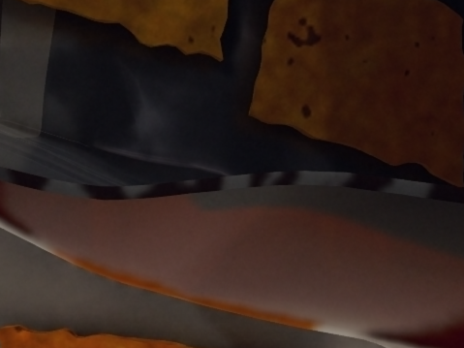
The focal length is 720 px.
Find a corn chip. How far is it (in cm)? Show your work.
Location: (374, 76)
Edge pixels: (267, 26), (463, 91)
Size in pixels = √((463 − 267)² + (91 − 26)²) = 206 px
True size ≈ 2.7 cm
Distance from the camera = focal length × true size ÷ size in pixels = 720 × 2.7 ÷ 206 = 9.4 cm
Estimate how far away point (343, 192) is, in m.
0.018
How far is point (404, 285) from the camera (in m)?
0.022
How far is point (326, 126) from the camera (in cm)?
9.2
